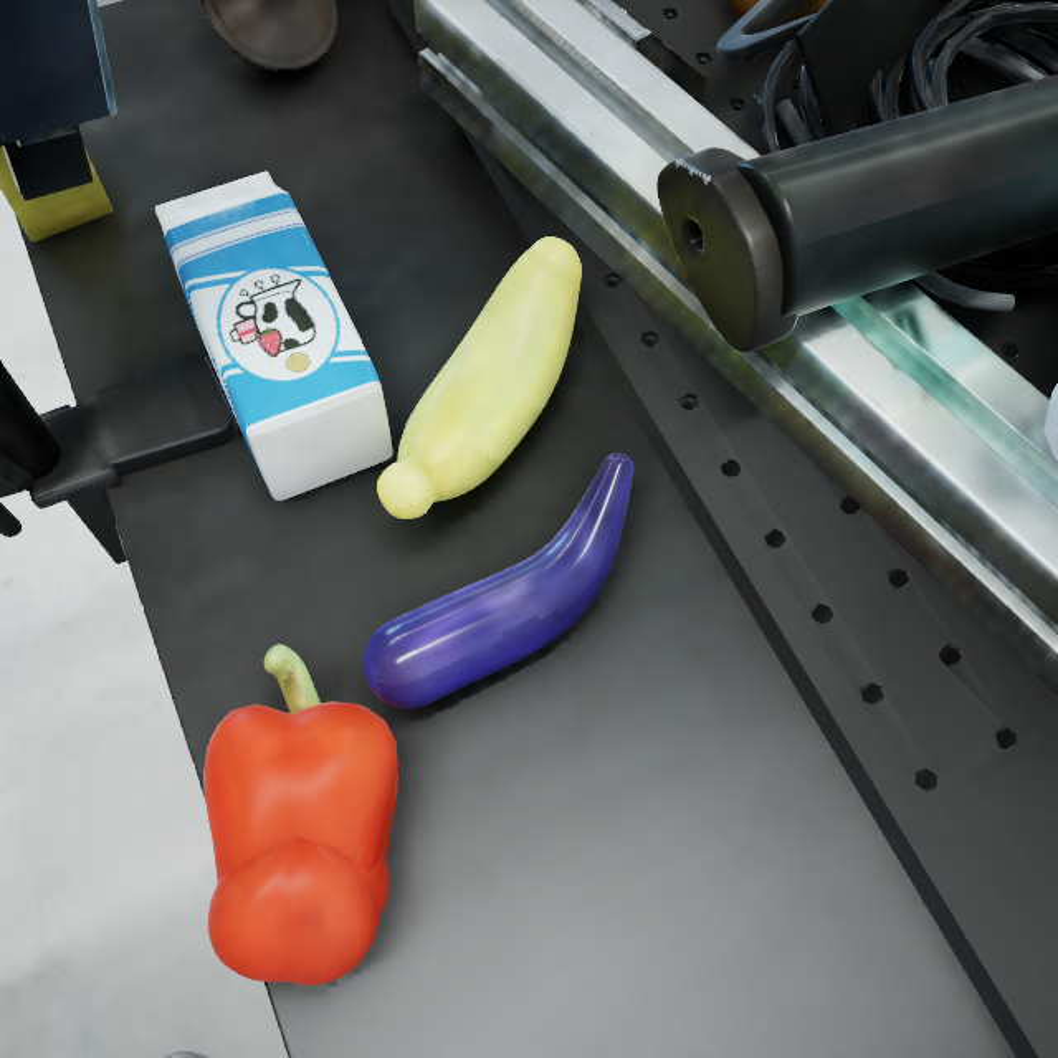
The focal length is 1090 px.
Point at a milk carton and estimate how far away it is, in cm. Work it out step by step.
Position in the image: (240, 306)
Endpoints: (210, 359), (342, 302)
Apparent size = sqrt((342 - 210)^2 + (359 - 302)^2) = 144 px
Physical size: about 4.0 cm
Depth = focal length * physical size / apparent size = 1090 * 4.0 / 144 = 30.3 cm
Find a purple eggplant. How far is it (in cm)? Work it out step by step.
Position in the image: (414, 676)
Endpoints: (380, 698), (624, 515)
Apparent size = sqrt((624 - 380)^2 + (698 - 515)^2) = 305 px
Physical size: about 8.4 cm
Depth = focal length * physical size / apparent size = 1090 * 8.4 / 305 = 30.0 cm
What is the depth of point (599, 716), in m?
0.300
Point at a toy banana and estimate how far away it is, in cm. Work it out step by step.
Position in the image: (521, 346)
Endpoints: (449, 358), (536, 418)
Apparent size = sqrt((536 - 449)^2 + (418 - 358)^2) = 106 px
Physical size: about 3.1 cm
Depth = focal length * physical size / apparent size = 1090 * 3.1 / 106 = 31.9 cm
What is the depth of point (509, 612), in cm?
28.6
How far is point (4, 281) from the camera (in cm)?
125.0
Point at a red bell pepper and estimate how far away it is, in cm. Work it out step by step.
Position in the image: (316, 908)
Endpoints: (284, 981), (309, 672)
Apparent size = sqrt((309 - 284)^2 + (981 - 672)^2) = 310 px
Physical size: about 7.2 cm
Depth = focal length * physical size / apparent size = 1090 * 7.2 / 310 = 25.3 cm
